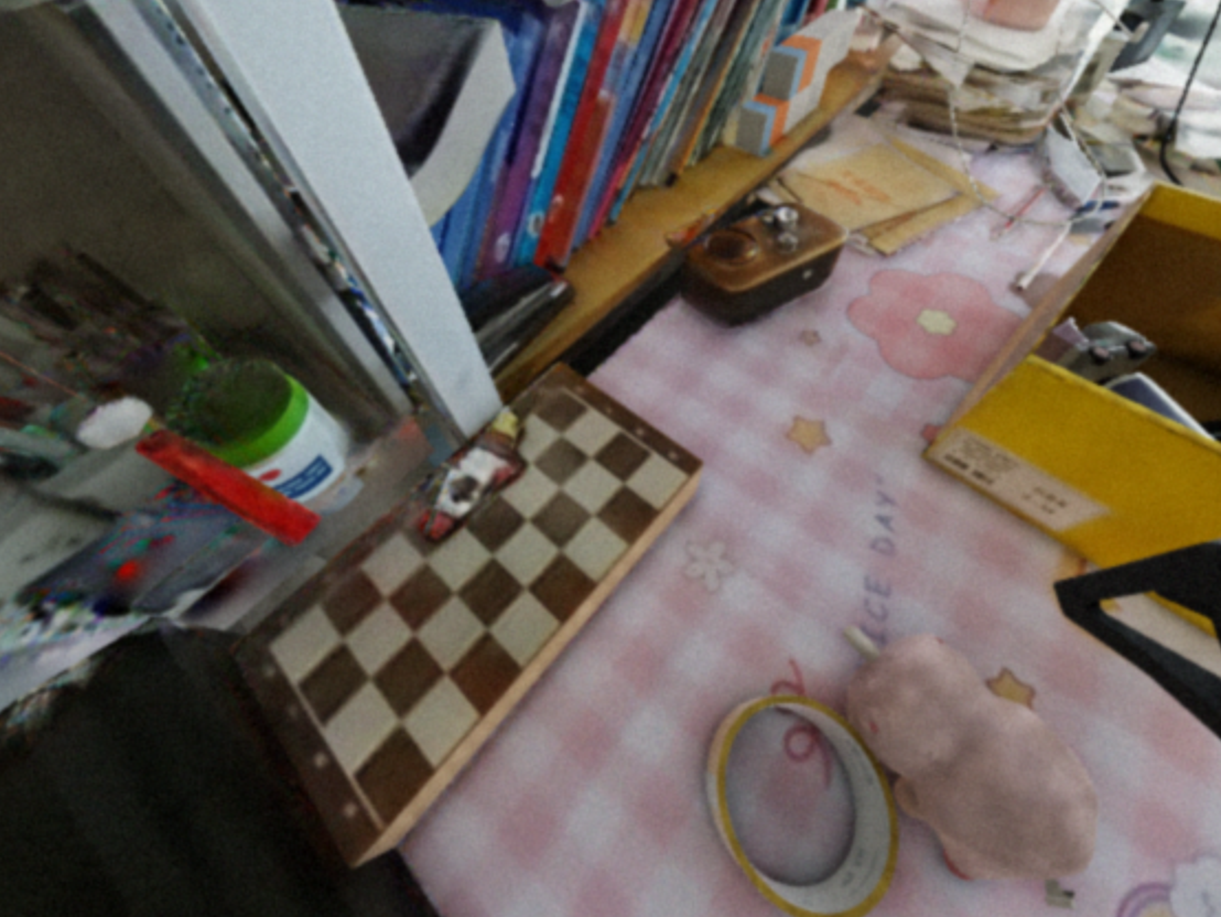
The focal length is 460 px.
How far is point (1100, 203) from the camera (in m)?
0.488
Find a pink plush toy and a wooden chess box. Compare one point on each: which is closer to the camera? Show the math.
Pink plush toy: at (997, 810), depth ~ 19.7 cm
Wooden chess box: at (377, 754), depth ~ 23.9 cm
Compare the depths: 19.7 < 23.9
Closer to the camera: pink plush toy
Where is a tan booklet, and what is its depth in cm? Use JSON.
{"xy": [856, 175], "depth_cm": 53.9}
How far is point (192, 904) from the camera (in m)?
0.209
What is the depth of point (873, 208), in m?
0.504
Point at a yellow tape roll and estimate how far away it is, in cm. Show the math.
Position in the image: (867, 865)
Edge pixels: (734, 856), (877, 760)
Size in the image = sqrt((877 - 734)**2 + (856 - 760)**2) = 172 px
Physical size ~ 8.3 cm
Distance = focal length * physical size / size in the image = 460 * 8.3 / 172 = 22.2 cm
